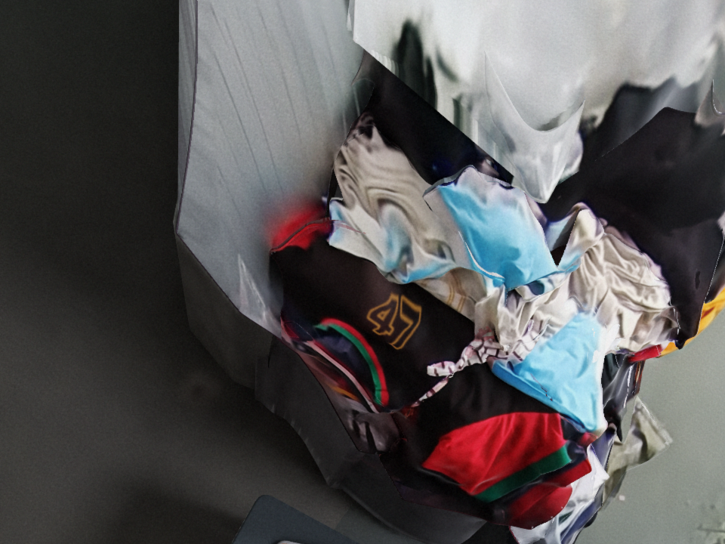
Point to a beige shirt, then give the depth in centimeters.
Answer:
(616, 270), 156.9 centimeters

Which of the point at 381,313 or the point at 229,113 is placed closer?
the point at 381,313

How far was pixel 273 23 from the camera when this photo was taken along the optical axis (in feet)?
5.223

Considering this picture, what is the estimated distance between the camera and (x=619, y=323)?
62.70 inches

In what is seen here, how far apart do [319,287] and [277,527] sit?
17.20 inches

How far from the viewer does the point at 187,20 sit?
1.603m

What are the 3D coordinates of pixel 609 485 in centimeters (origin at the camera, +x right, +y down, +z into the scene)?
(53.0, 45.8, 198.5)

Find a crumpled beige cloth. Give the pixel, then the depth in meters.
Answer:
(403, 210), 1.503 meters

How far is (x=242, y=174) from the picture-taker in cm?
155.2

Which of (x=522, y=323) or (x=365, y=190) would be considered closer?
(x=522, y=323)

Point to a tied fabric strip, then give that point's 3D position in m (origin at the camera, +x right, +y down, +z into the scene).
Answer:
[482, 349], at (0.187, 0.120, 1.436)

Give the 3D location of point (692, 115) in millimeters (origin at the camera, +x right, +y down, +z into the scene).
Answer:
(562, -266, 1578)

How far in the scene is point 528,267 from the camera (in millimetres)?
1420

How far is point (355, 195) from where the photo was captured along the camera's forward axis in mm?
1544

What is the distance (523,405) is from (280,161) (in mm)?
568

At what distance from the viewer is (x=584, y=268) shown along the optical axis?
1.548 m

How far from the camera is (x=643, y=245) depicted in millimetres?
1572

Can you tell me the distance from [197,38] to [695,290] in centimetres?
97.3

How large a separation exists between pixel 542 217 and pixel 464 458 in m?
0.400

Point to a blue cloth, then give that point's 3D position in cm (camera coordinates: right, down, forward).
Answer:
[502,228], at (21.6, -6.7, 142.9)
